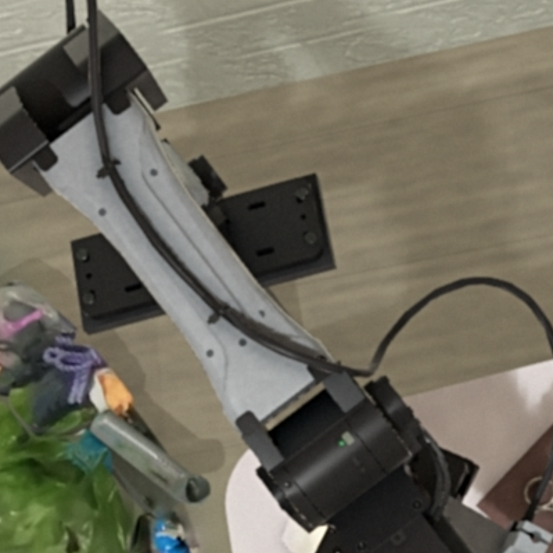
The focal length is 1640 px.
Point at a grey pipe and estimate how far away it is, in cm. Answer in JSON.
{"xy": [168, 471], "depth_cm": 146.7}
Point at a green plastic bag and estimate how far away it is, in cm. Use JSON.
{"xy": [22, 537], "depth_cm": 151.2}
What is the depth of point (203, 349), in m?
0.856
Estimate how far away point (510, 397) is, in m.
1.235
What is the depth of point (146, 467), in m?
1.474
